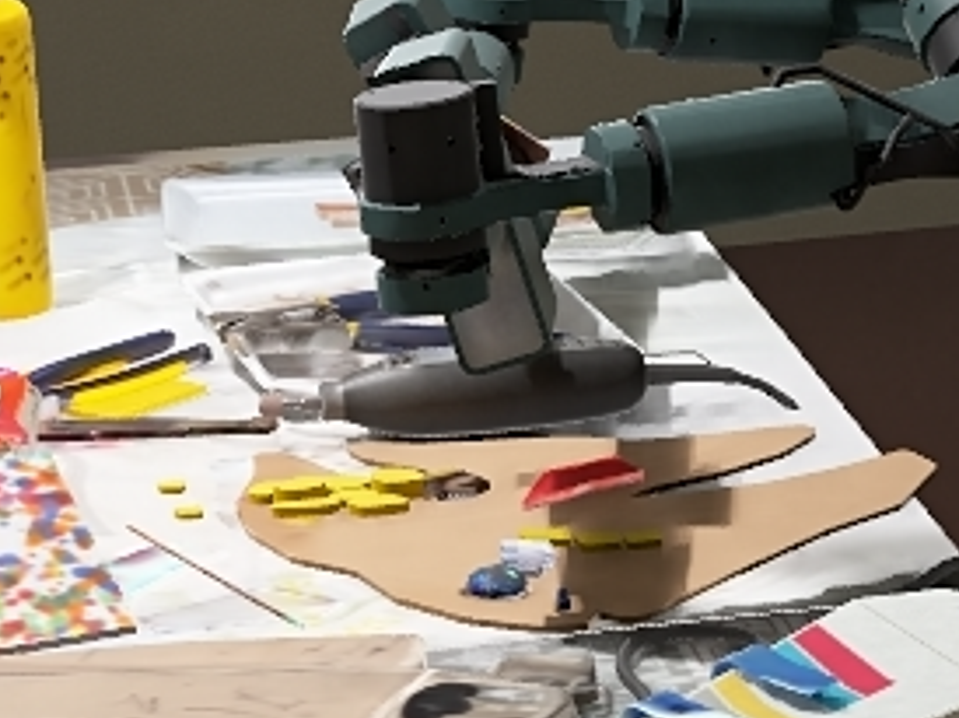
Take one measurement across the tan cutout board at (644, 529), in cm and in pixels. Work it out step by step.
Actual span ~ 29.3 cm
Opposite edges: (259, 546), (870, 520)
Apparent span = sqrt((870 - 259)**2 + (546 - 520)**2) = 612 px
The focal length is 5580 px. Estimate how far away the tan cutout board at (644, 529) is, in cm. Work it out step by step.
Distance from the camera = focal length * actual span / apparent span = 5580 * 29.3 / 612 = 267.1 cm
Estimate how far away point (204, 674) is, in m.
2.435
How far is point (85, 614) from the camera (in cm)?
256.4
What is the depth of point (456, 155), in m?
2.488
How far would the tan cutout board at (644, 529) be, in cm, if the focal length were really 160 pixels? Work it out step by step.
Distance from the camera = focal length * actual span / apparent span = 160 * 29.3 / 612 = 7.7 cm
